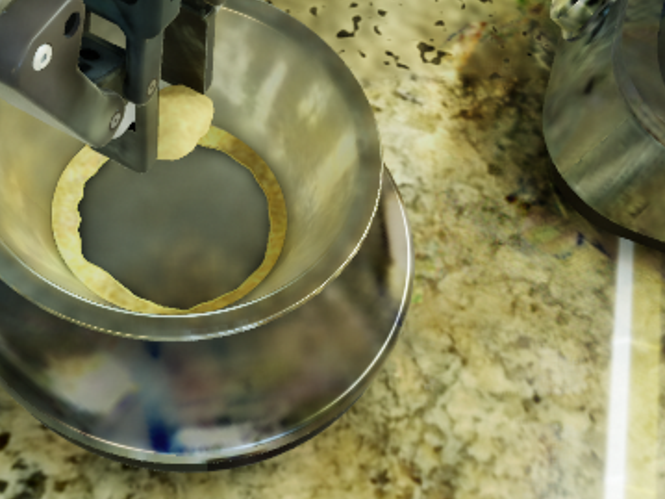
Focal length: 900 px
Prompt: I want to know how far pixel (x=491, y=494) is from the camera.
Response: 34.0 cm

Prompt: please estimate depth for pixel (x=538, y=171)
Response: 41.9 cm

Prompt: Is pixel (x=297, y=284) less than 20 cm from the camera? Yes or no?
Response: no

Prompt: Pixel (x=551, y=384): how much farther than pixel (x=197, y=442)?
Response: 6.8 cm

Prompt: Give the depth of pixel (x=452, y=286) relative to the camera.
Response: 38.2 cm

